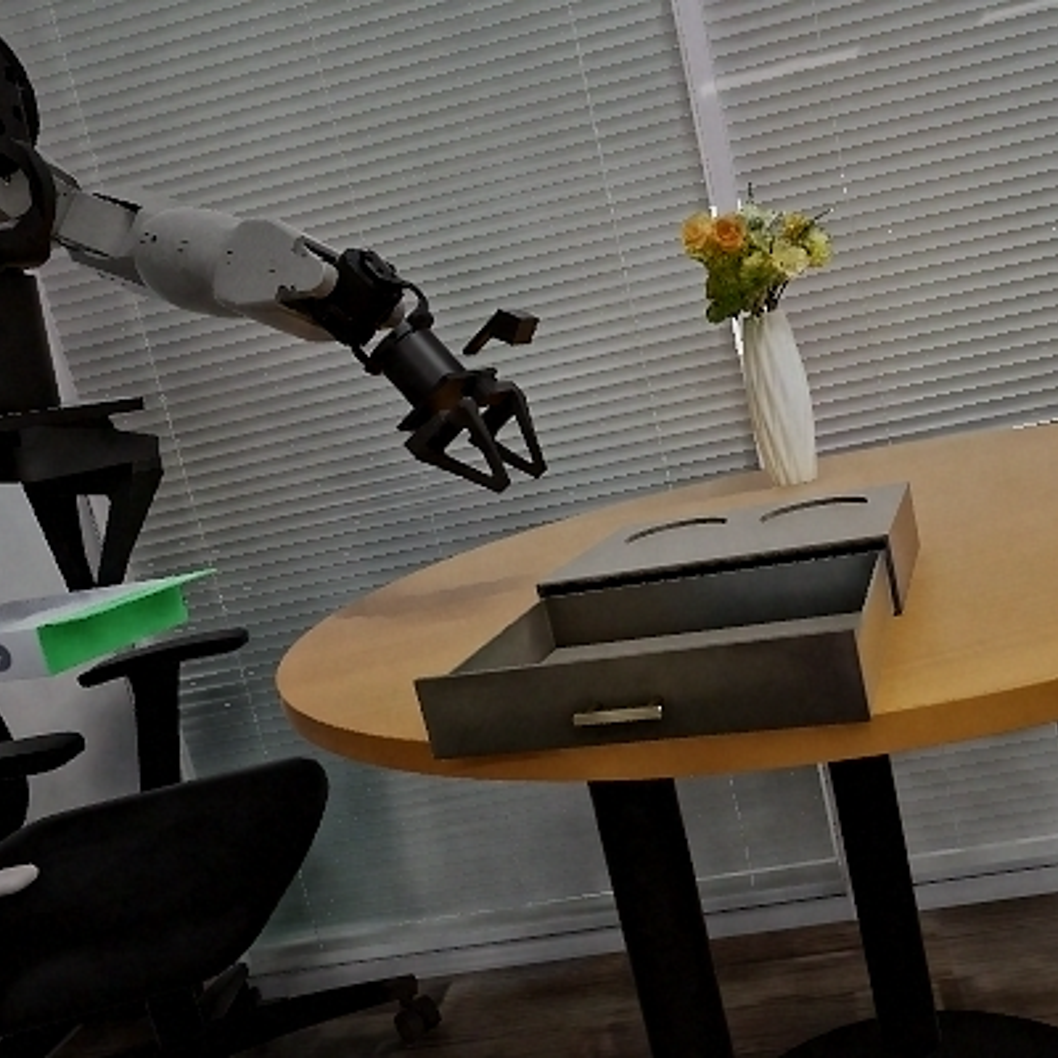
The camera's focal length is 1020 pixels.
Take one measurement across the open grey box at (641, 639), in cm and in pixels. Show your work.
Actual span ≈ 29.0 cm
Edge pixels: (452, 669), (907, 598)
Span in pixels = √((907 - 452)² + (669 - 598)²) = 461 px
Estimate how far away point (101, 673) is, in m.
1.539
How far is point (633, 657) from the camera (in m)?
0.500
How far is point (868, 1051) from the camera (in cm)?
131.5
